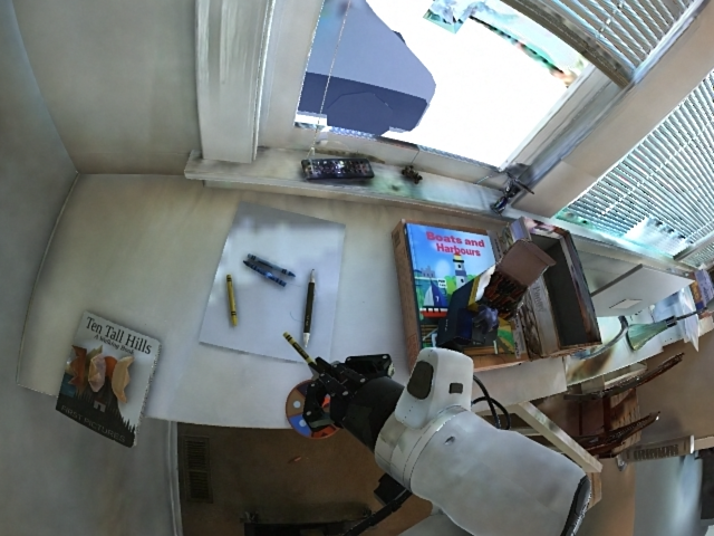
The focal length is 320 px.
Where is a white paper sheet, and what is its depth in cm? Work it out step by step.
Location: (271, 240)
Edge pixels: (217, 270), (336, 296)
Size in the image = √((336 − 217)² + (296 − 270)²) = 122 px
Physical size ≈ 21.5 cm
Distance from the camera = focal length × physical size / size in the image = 320 × 21.5 / 122 = 56.4 cm
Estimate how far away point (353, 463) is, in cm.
136.5
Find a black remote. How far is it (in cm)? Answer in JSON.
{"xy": [353, 165], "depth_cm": 57.7}
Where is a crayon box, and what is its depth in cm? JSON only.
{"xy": [530, 260], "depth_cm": 42.7}
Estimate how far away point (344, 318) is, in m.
0.542
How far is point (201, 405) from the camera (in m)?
0.413
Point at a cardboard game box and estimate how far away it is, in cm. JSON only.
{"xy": [398, 251], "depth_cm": 60.8}
